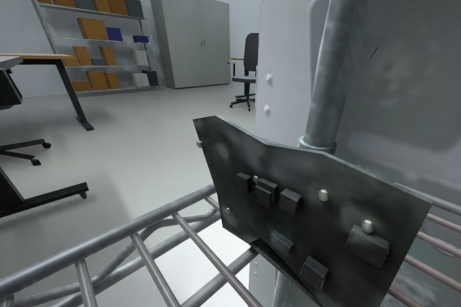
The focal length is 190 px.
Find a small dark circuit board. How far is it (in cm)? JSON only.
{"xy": [344, 267], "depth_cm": 5.1}
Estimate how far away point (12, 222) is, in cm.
101.5
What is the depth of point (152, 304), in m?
0.710
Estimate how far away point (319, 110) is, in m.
0.145
